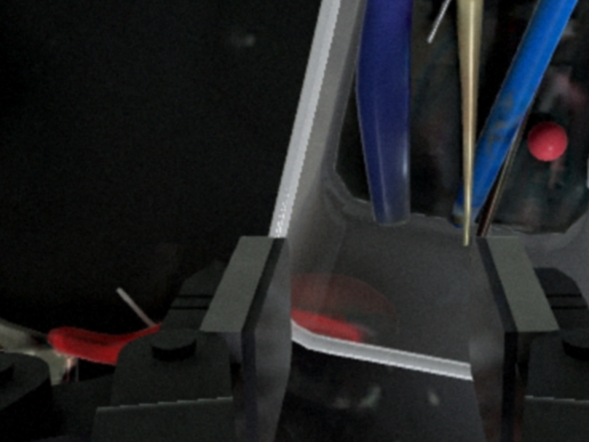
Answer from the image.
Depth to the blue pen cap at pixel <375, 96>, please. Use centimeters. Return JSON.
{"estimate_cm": 22.8}
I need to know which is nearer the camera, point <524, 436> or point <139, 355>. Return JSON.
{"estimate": "point <524, 436>"}
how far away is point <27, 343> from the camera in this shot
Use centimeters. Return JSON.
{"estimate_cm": 27.8}
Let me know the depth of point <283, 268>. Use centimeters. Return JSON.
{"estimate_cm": 15.3}
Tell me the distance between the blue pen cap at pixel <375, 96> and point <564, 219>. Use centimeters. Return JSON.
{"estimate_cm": 5.5}
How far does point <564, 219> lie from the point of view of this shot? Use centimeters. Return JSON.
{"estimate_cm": 24.3}
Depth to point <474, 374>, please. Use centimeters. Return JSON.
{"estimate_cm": 15.5}
